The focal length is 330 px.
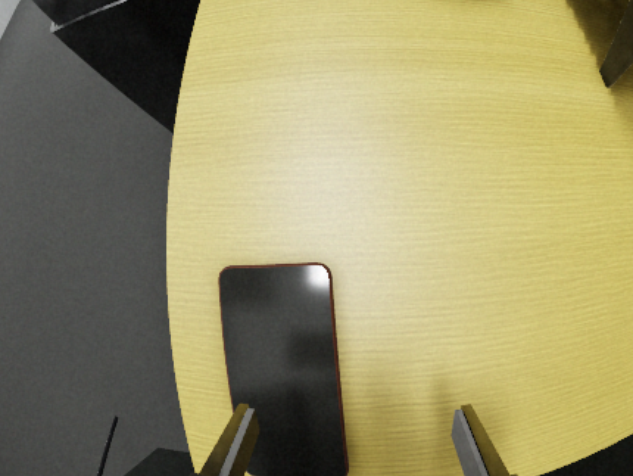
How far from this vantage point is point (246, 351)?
0.201 metres

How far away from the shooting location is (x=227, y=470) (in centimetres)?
9.0

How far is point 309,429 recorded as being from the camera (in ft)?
0.632

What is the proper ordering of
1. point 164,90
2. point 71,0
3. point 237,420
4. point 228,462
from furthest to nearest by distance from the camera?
point 164,90
point 71,0
point 237,420
point 228,462

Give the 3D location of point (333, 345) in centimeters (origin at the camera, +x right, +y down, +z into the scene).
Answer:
(0.9, 6.6, 19.5)

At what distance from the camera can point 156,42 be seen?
34.3 cm

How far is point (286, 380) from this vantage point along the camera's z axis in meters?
0.197

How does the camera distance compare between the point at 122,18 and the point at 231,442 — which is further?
the point at 122,18

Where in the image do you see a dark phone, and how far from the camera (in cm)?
[303, 397], 19.5 cm

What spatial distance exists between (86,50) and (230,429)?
486 mm

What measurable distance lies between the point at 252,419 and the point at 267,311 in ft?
0.286

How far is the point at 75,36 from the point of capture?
29.5 centimetres

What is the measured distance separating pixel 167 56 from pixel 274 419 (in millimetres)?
443

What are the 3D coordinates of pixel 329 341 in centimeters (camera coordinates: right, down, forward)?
(0.7, 6.3, 19.6)

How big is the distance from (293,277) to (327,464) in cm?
13.2

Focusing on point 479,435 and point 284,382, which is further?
point 284,382

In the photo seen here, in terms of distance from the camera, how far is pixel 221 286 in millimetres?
207

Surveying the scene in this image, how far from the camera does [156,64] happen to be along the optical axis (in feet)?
1.284
